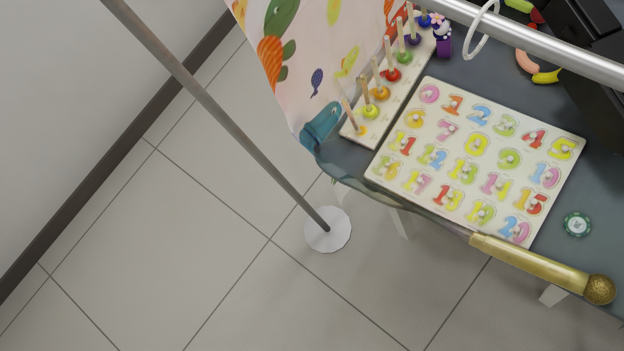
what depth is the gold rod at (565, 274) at 82.6 cm
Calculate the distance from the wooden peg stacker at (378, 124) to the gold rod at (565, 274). 40.9 cm
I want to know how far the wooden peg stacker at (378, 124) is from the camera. 101.6 cm
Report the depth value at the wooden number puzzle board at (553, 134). 93.0 cm
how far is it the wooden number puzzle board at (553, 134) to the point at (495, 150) 10.0 cm
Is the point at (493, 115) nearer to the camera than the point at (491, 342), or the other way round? the point at (493, 115)
